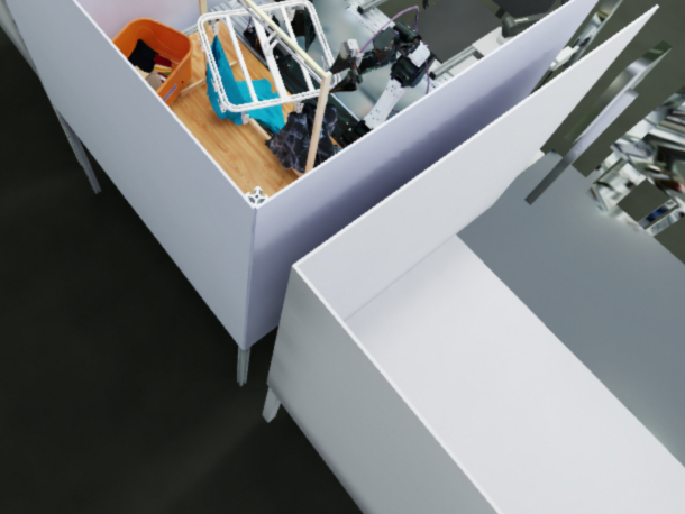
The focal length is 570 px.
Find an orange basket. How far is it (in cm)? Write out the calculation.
Location: (148, 29)
Edge pixels: (133, 19), (187, 82)
Apparent size = √((187 - 133)² + (82 - 19)²) = 83 px
Physical size ≈ 30.1 cm
Distance from the camera = focal length × physical size / apparent size = 570 × 30.1 / 83 = 206.7 cm
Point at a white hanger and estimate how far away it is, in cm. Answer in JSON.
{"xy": [204, 44], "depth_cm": 166.8}
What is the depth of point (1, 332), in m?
2.485
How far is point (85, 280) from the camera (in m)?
2.620
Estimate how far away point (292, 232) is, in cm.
117.1
